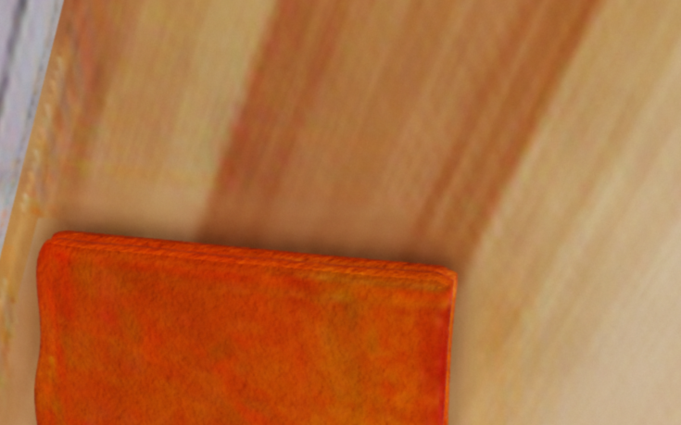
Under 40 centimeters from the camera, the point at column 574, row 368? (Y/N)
Y.
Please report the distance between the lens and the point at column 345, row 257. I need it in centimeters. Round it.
About 19 centimeters.
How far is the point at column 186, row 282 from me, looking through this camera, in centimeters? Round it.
About 19 centimeters.
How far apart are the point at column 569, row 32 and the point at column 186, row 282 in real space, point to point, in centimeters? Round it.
About 10 centimeters.
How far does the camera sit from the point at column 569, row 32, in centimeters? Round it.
About 16 centimeters.
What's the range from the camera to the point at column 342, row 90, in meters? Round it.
About 0.18 meters.
